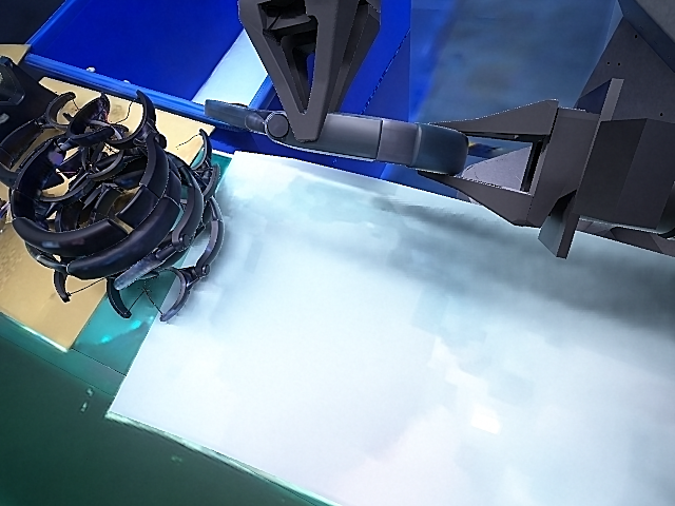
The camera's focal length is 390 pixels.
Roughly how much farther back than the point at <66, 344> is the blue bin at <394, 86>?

approx. 69.4 centimeters

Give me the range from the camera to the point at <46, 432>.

approx. 45.3 centimeters

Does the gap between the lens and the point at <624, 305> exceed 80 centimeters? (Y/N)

N

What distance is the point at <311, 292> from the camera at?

approx. 46.4 centimeters

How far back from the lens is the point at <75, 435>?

approx. 44.6 centimeters

